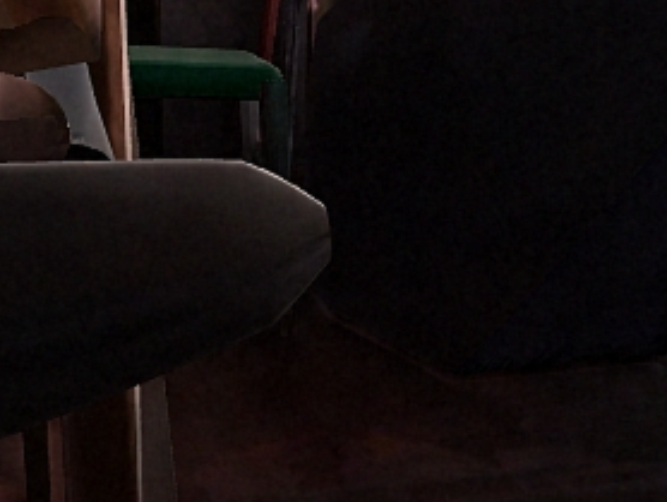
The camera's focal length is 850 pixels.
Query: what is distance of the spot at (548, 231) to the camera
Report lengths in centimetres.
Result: about 107.7 centimeters
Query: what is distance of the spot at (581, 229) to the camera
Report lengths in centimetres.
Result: about 101.9 centimeters
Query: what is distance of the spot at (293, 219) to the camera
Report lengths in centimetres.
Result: about 18.4 centimeters
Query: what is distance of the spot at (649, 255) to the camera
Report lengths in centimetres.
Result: about 108.9 centimeters
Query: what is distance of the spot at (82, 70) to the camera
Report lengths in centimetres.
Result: about 41.7 centimeters
